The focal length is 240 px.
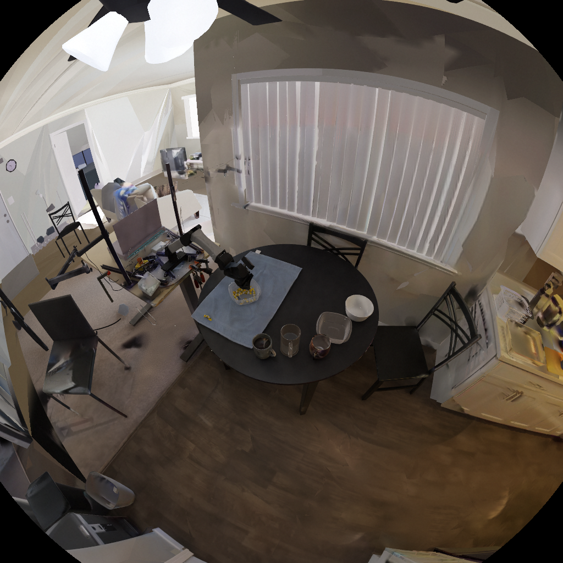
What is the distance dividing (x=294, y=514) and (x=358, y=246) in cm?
191.3

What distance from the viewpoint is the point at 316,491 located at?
44.03 inches

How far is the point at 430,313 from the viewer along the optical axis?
57.33 inches

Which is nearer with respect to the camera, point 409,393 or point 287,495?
point 287,495

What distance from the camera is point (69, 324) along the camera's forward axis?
4.043ft

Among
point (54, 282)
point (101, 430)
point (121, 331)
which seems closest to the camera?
point (54, 282)

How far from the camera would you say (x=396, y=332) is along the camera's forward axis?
1.566 m

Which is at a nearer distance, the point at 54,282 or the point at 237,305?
the point at 54,282

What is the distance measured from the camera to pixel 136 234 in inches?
57.23

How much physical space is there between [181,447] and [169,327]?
1.122 m

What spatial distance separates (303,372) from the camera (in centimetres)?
103.3

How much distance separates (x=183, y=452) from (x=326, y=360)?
125.3cm

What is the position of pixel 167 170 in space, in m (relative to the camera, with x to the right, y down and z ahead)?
(-0.764, -0.742, 1.349)

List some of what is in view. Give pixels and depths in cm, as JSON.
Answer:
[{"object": "empty clear plastic container", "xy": [337, 329], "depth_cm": 120.5}, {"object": "waste basket", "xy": [120, 494], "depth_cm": 77.9}, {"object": "black chair", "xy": [398, 361], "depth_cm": 139.7}]

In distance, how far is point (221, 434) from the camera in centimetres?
141.6

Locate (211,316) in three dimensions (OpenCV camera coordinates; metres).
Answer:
(-0.377, 0.192, 1.244)

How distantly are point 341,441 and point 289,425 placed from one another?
1.280 feet

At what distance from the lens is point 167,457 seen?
1234mm
